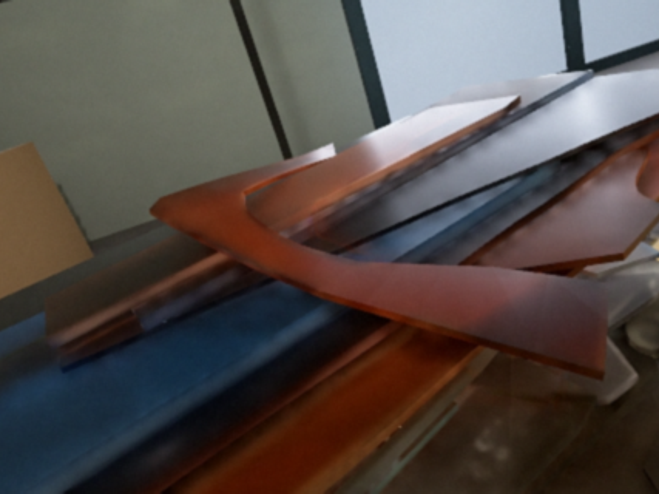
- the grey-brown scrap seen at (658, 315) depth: 31.4 cm.
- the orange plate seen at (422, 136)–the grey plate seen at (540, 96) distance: 9.1 cm.
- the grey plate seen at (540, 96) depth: 32.8 cm.
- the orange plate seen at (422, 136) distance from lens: 30.7 cm.
